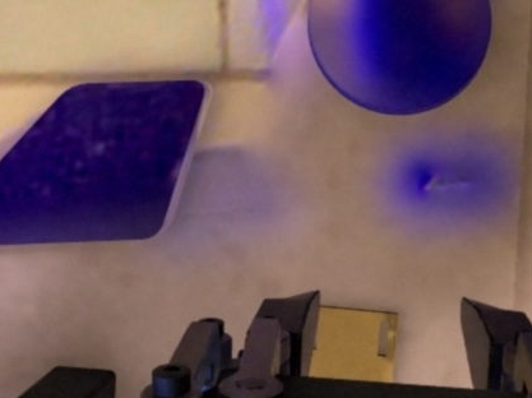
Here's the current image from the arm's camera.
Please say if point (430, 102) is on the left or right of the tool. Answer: Right.
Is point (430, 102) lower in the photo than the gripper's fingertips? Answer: No.
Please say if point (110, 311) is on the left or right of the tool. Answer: Left.
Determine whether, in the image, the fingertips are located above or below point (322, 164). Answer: Below.
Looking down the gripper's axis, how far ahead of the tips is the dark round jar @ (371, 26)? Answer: 1.4 cm.
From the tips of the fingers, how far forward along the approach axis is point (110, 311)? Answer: 4.5 cm.
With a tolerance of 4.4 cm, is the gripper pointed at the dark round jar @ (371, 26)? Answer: No.
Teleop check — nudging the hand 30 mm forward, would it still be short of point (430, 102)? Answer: No.
